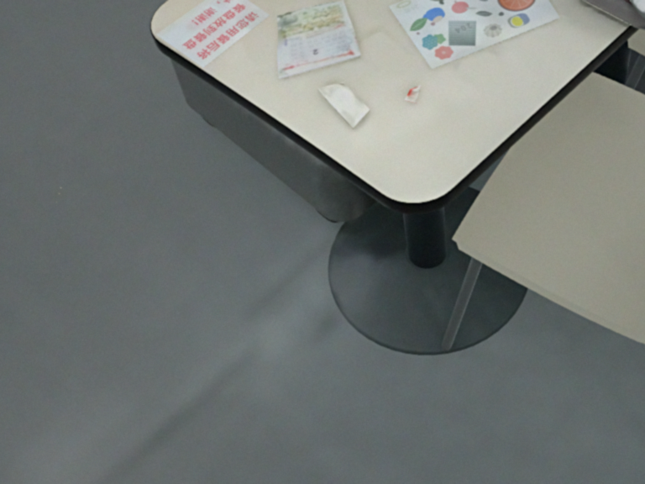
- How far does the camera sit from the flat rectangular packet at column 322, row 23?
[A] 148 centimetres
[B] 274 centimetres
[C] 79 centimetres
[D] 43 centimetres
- [A]
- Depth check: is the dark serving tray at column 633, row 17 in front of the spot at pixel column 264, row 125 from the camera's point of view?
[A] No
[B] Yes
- [B]
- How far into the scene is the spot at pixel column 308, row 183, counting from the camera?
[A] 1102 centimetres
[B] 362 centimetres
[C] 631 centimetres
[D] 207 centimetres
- [D]
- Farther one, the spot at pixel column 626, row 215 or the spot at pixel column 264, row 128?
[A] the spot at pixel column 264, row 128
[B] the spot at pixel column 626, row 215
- [A]
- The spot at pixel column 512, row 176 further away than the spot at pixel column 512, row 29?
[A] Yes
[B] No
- [A]
